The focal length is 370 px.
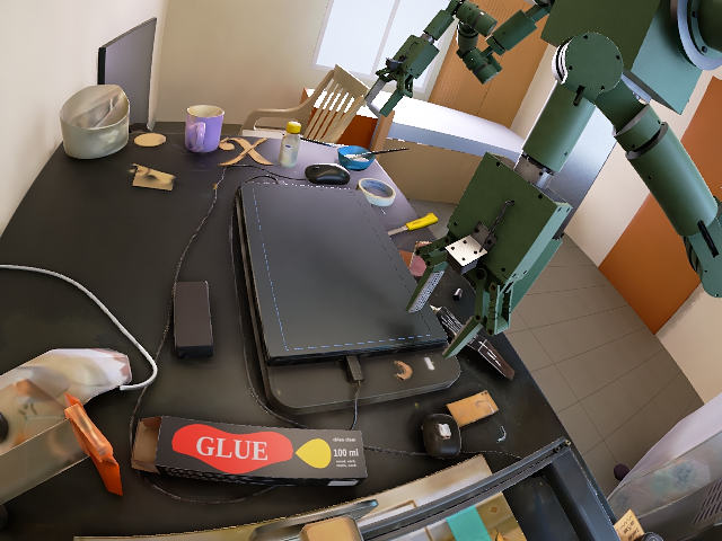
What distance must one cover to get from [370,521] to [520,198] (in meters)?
0.336

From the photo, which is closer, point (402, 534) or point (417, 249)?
point (402, 534)

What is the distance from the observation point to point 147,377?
354 millimetres

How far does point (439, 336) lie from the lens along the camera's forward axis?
475 mm

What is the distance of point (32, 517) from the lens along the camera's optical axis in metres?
0.188

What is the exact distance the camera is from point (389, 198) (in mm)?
786

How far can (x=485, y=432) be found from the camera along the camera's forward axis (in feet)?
1.411

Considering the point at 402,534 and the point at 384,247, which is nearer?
the point at 402,534

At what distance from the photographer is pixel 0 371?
0.889 feet

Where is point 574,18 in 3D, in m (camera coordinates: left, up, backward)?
(-0.414, 0.488, -0.508)

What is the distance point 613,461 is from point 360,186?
1.734m

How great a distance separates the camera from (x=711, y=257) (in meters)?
0.284

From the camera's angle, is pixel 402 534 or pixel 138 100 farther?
pixel 138 100

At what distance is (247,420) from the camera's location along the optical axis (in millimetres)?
359

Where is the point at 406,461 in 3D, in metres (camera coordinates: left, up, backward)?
(-0.052, -0.216, -0.374)

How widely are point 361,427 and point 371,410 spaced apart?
0.090ft

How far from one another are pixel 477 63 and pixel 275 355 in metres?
1.030
